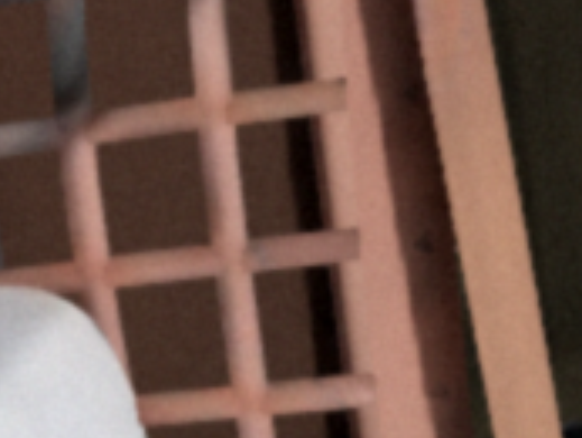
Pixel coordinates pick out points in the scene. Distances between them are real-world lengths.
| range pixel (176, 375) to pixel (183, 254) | 173 millimeters |
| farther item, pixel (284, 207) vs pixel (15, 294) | pixel (284, 207) |
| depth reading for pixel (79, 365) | 223 millimeters |
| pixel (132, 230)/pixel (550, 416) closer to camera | pixel (550, 416) |
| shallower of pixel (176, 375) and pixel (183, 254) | pixel (183, 254) |
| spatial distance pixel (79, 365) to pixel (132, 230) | 169 millimeters |
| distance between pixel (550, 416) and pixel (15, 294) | 72 millimeters |
